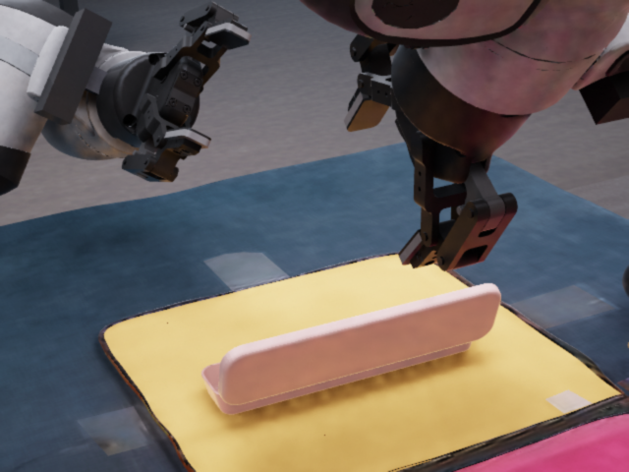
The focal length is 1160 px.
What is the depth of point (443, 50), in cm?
52.5
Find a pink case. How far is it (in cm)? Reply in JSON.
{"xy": [368, 346], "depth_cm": 76.6}
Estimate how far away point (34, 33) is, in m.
0.987
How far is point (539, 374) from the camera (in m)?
0.801
